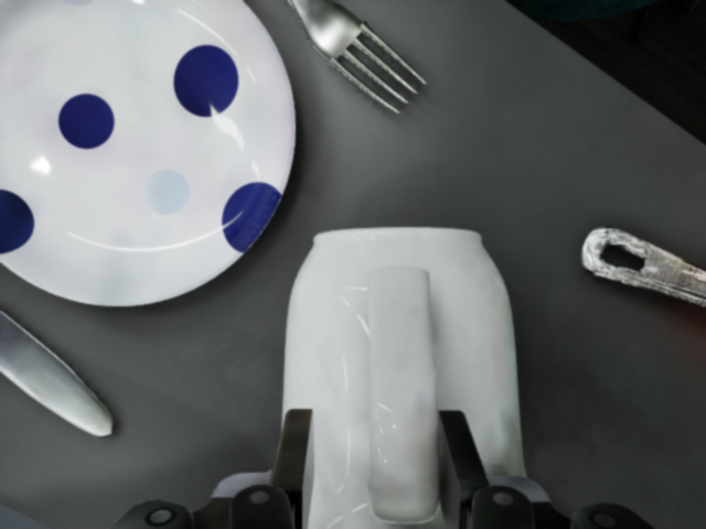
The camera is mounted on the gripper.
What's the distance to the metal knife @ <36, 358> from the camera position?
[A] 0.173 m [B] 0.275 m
B

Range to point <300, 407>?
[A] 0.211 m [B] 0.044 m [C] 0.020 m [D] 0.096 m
A

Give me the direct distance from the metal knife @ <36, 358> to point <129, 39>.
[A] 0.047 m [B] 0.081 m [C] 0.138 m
C

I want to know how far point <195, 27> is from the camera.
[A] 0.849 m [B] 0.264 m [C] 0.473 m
B

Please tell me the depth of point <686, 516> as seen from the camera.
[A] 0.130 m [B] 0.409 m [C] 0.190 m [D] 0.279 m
D

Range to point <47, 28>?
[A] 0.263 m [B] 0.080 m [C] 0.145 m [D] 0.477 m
A

